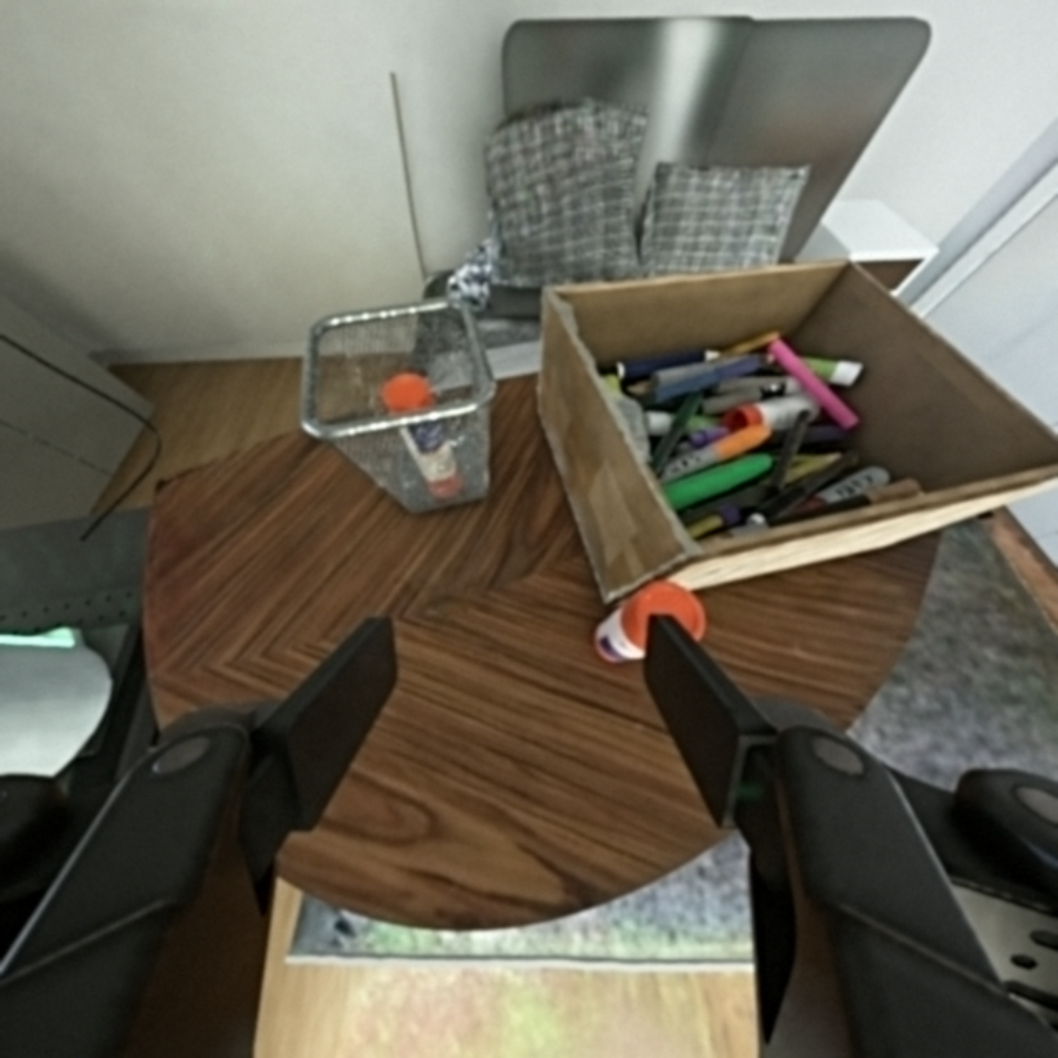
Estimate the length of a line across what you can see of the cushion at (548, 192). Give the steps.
True size: about 45.6 cm
Opposite edges: (486, 192), (633, 192)
Size in pixels = 633 - 486 = 147 px
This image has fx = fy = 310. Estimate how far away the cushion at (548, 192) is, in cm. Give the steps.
Depth = focal length * true size / size in pixels = 310 * 45.6 / 147 = 96.2 cm
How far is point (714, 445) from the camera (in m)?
0.209
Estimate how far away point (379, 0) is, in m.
0.944
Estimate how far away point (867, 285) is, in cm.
22.4
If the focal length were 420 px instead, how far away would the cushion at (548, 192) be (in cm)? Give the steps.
Depth = focal length * true size / size in pixels = 420 * 45.6 / 147 = 130.3 cm
